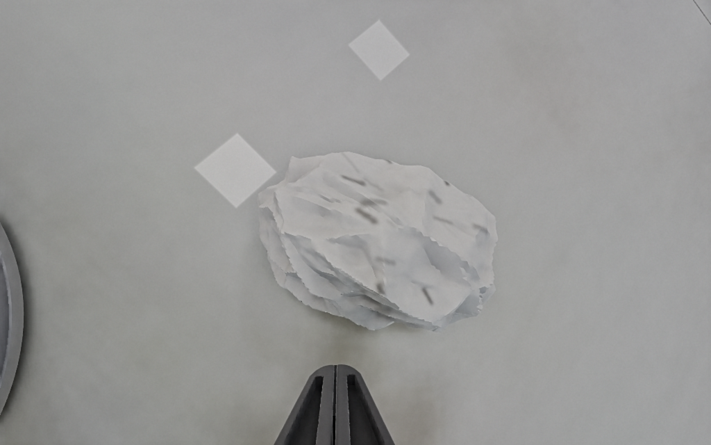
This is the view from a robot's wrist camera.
### Calculate the tool-frame translation, excluding approach, that aligns the gripper with the surface at column 357, row 45. Answer in a sentence.
The offset is 0.014 meters right and 0.173 meters up.

### If the end effector should aim straight at the surface at column 147, row 96, what in-plane move is needed? Answer in a sentence.
That's 0.106 meters left and 0.122 meters up.

### Which way is the surface at column 208, row 272 from the fingertips, left or right, and how far? Tell me briefly.
For the surface at column 208, row 272: 0.071 meters left.

### wrist cam: the surface at column 208, row 272 above or below the jaws' center line, how far
Answer in a sentence.
Moving 0.024 meters up aligns it.

### What distance along the pointing axis separates the jaws from the surface at column 147, row 96? Tell me briefly.
Roughly 0.070 meters.

### Quick check: fingertips to the surface at column 357, row 45, along the approach axis, how far? Answer in a sentence.
It's 0.097 meters.

